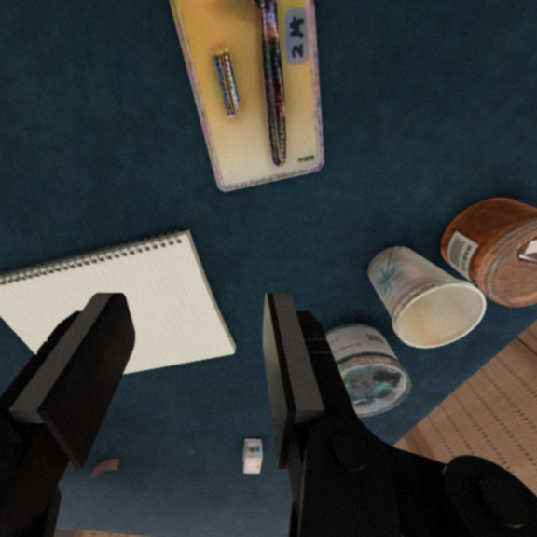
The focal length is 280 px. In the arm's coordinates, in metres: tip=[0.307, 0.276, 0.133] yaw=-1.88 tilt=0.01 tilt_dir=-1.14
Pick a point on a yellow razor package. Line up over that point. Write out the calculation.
Yellow razor package: pixel (241, 69)
Going straight down, the gripper lands at: (221, 170)
Error right in the image ≈ 0.017 m
Error up in the image ≈ 0.075 m
Image right, in the arm's axes = (cos(yaw), sin(yaw)) = (cos(-1.88), sin(-1.88)) = (-0.304, -0.953)
Image up, in the arm's axes = (-sin(yaw), cos(yaw)) = (0.953, -0.304)
Move = error right × image right + error up × image up = 0.017 × (-0.304, -0.953) + 0.075 × (0.953, -0.304) = (0.066, -0.039) m
New position = tip + move = (0.307, 0.276) + (0.066, -0.039) = (0.373, 0.237) m
Distance to move = √(0.066² + (-0.039)²) = 0.077 m
Already lined up (within 0.02 m)? 0.077 ≥ 0.02, so no
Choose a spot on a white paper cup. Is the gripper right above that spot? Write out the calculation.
White paper cup: pixel (421, 304)
Going straight down, the gripper lands at: (221, 170)
Error right in the image ≈ 0.207 m
Error up in the image ≈ -0.128 m
Image right, in the arm's axes = (cos(yaw), sin(yaw)) = (cos(-1.88), sin(-1.88)) = (-0.304, -0.953)
Image up, in the arm's axes = (-sin(yaw), cos(yaw)) = (0.953, -0.304)
Move = error right × image right + error up × image up = 0.207 × (-0.304, -0.953) + (-0.128) × (0.953, -0.304) = (-0.185, -0.158) m
New position = tip + move = (0.307, 0.276) + (-0.185, -0.158) = (0.122, 0.118) m
Distance to move = √((-0.185)² + (-0.158)²) = 0.243 m
Lined up (within 0.02 m)? 0.243 ≥ 0.02, so no
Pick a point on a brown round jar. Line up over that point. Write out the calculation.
Brown round jar: pixel (457, 243)
Going straight down, the gripper lands at: (221, 170)
Error right in the image ≈ 0.228 m
Error up in the image ≈ -0.065 m
Image right, in the arm's axes = (cos(yaw), sin(yaw)) = (cos(-1.88), sin(-1.88)) = (-0.304, -0.953)
Image up, in the arm's axes = (-sin(yaw), cos(yaw)) = (0.953, -0.304)
Move = error right × image right + error up × image up = 0.228 × (-0.304, -0.953) + (-0.065) × (0.953, -0.304) = (-0.131, -0.198) m
New position = tip + move = (0.307, 0.276) + (-0.131, -0.198) = (0.176, 0.078) m
Distance to move = √((-0.131)² + (-0.198)²) = 0.237 m
Already lined up (within 0.02 m)? 0.237 ≥ 0.02, so no
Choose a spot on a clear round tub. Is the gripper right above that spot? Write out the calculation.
Clear round tub: pixel (350, 343)
Going straight down, the gripper lands at: (221, 170)
Error right in the image ≈ 0.146 m
Error up in the image ≈ -0.192 m
Image right, in the arm's axes = (cos(yaw), sin(yaw)) = (cos(-1.88), sin(-1.88)) = (-0.304, -0.953)
Image up, in the arm's axes = (-sin(yaw), cos(yaw)) = (0.953, -0.304)
Move = error right × image right + error up × image up = 0.146 × (-0.304, -0.953) + (-0.192) × (0.953, -0.304) = (-0.227, -0.081) m
New position = tip + move = (0.307, 0.276) + (-0.227, -0.081) = (0.080, 0.195) m
Distance to move = √((-0.227)² + (-0.081)²) = 0.241 m
Lined up (within 0.02 m)? 0.241 ≥ 0.02, so no
